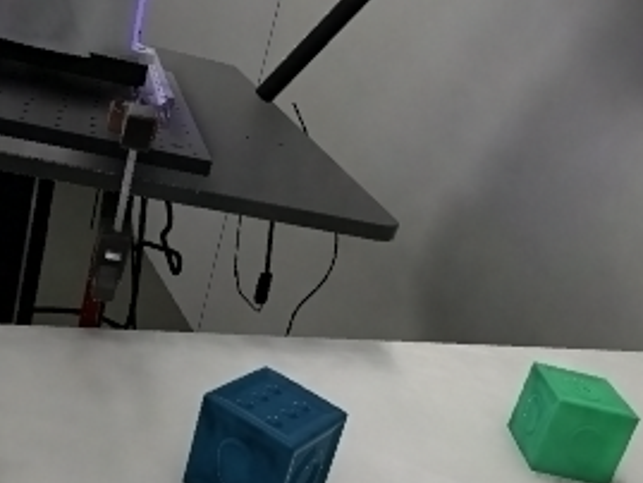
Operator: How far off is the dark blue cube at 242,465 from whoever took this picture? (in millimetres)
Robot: 366
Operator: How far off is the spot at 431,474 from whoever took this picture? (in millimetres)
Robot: 467
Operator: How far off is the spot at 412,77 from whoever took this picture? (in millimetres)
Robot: 1254
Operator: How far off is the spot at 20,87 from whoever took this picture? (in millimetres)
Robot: 632
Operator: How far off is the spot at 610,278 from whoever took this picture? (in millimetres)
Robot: 886
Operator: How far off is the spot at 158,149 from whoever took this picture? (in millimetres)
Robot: 555
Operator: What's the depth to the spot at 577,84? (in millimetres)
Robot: 956
